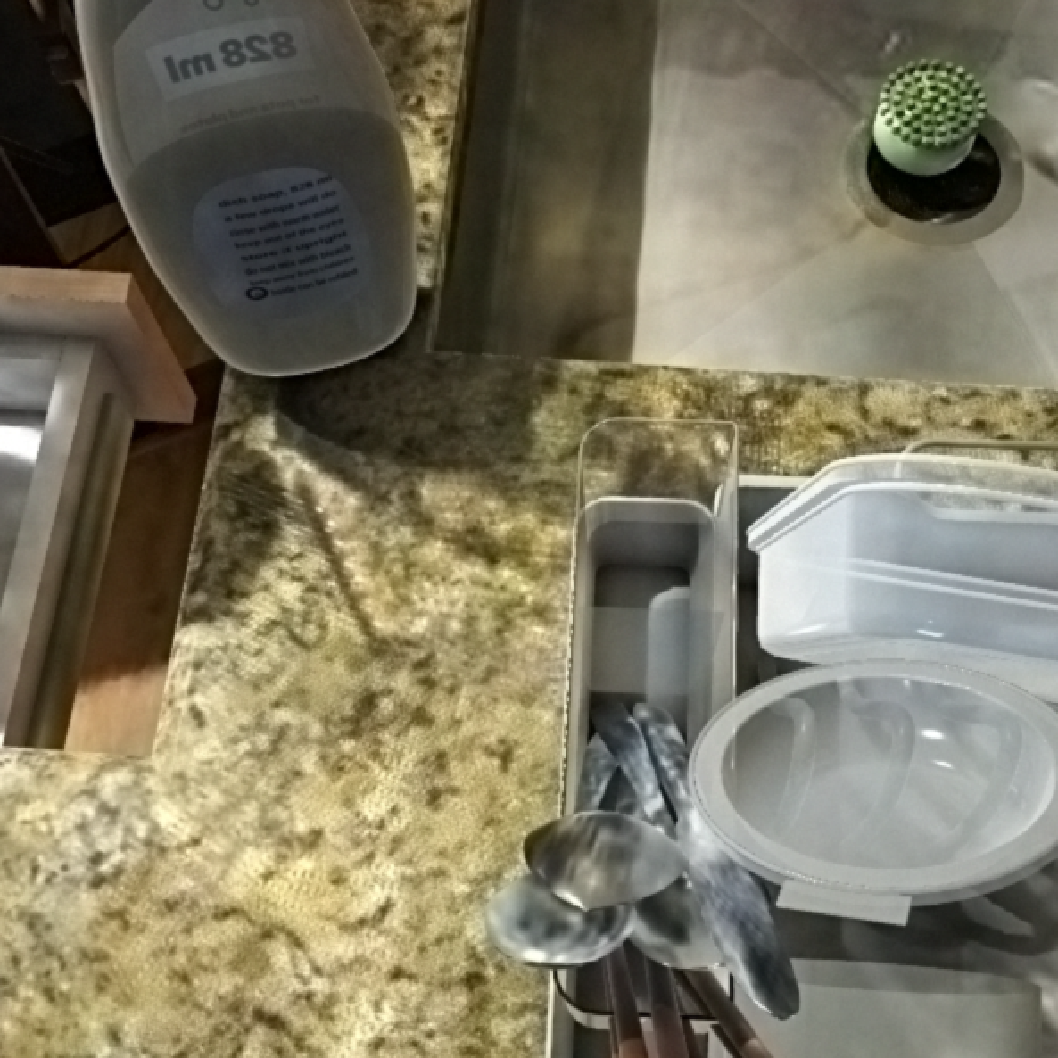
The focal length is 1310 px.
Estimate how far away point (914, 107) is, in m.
0.803
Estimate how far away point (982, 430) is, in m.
0.583
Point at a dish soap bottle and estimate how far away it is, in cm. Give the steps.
Position in the image: (304, 173)
Opposite edges: (116, 193), (402, 140)
Size in the image = sqrt((402 - 116)^2 + (193 - 140)^2) = 291 px
Real size: about 10.7 cm
Depth = focal length * real size / size in the image = 1310 * 10.7 / 291 = 48.2 cm
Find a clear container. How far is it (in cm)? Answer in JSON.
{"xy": [851, 582], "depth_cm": 33.9}
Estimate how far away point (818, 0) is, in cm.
86.9
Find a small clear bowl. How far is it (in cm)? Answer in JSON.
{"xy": [948, 809], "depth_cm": 33.2}
